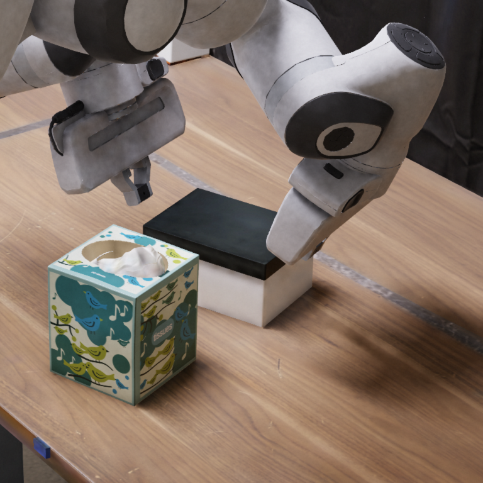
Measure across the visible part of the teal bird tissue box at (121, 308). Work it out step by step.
Physical span ~ 18.3 cm
Endpoints: (119, 400), (124, 228)
Span in pixels = sqrt((124 - 119)**2 + (400 - 228)**2) = 172 px
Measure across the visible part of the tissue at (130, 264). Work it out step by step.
Physical span ~ 6.2 cm
Endpoints: (102, 269), (162, 259)
Span in pixels = sqrt((162 - 102)**2 + (269 - 259)**2) = 61 px
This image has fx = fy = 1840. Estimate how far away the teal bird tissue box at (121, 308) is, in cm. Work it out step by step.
Depth = focal length * physical span / span in pixels = 1840 * 18.3 / 172 = 195.8 cm
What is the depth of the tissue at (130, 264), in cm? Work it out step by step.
Depth = focal length * physical span / span in pixels = 1840 * 6.2 / 61 = 187.0 cm
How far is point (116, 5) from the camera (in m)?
1.410
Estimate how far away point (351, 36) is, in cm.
242.6
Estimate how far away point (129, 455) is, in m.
1.806
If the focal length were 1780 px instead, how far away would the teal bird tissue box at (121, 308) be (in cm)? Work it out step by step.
Depth = focal length * physical span / span in pixels = 1780 * 18.3 / 172 = 189.4 cm
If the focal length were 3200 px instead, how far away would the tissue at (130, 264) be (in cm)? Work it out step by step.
Depth = focal length * physical span / span in pixels = 3200 * 6.2 / 61 = 325.2 cm
